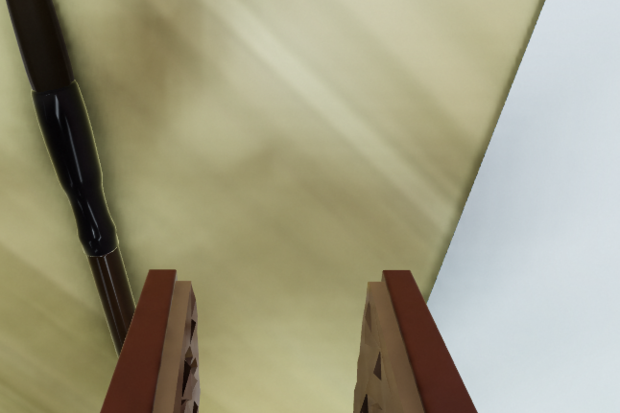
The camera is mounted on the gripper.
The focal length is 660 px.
1. left or right of the jaws: point (612, 150)
Right.
2. By how much, and which way, is the sumi brush at (48, 55) off to the side of the gripper?
Left 1.7 inches.
3. In the gripper's own coordinates, how far up or down is the sumi brush at (48, 55) from its approach axis?
Up 0.9 inches.
4. How much space is there between your fingertips and point (71, 278)?
3.5 inches.
